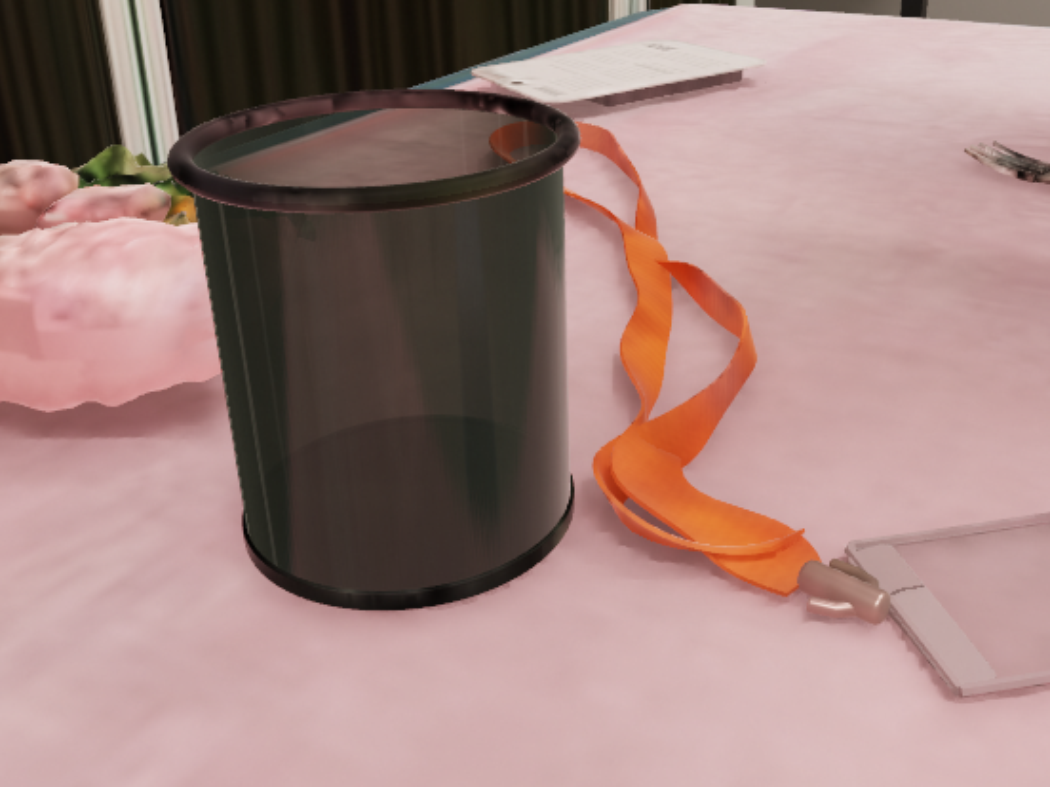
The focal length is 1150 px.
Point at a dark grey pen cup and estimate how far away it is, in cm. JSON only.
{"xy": [459, 447], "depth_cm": 25.0}
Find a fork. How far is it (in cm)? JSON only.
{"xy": [1009, 168], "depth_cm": 55.8}
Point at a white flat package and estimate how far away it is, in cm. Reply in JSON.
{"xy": [594, 82], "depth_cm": 70.2}
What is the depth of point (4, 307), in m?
0.308
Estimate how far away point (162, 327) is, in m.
0.307
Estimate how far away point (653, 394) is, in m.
0.349
